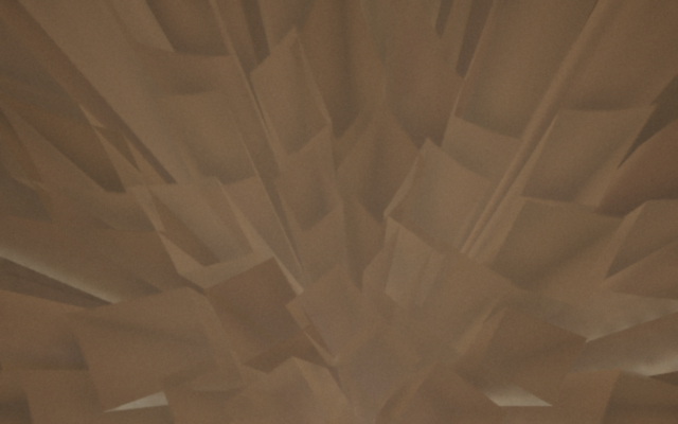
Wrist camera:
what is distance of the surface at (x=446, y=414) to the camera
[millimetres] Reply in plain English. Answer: The range from the camera to the surface at (x=446, y=414) is 22 millimetres.
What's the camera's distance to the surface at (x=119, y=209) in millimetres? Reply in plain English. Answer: Looking through the camera, the surface at (x=119, y=209) is about 16 millimetres away.
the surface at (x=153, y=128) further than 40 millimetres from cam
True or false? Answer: false
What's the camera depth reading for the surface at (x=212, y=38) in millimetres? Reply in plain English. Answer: In this image, the depth of the surface at (x=212, y=38) is roughly 18 millimetres.
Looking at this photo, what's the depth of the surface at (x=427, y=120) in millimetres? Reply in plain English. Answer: The estimated depth of the surface at (x=427, y=120) from the camera is 19 millimetres.
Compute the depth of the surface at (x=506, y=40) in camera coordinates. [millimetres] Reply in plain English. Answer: The estimated depth of the surface at (x=506, y=40) from the camera is 16 millimetres.
